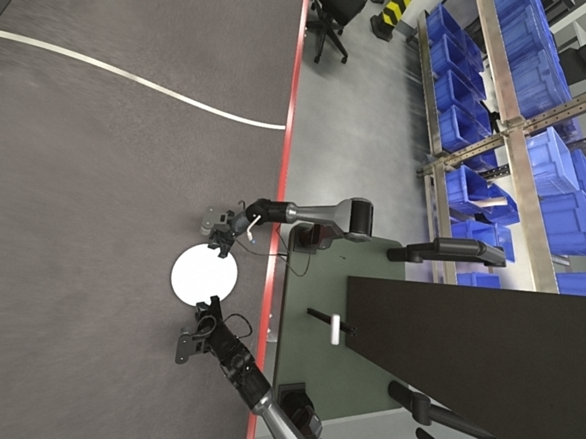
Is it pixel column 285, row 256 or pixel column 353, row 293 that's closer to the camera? pixel column 353, row 293
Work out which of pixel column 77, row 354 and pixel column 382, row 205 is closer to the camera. pixel column 77, row 354
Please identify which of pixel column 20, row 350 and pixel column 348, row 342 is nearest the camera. pixel column 20, row 350
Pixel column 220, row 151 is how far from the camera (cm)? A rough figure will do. 77
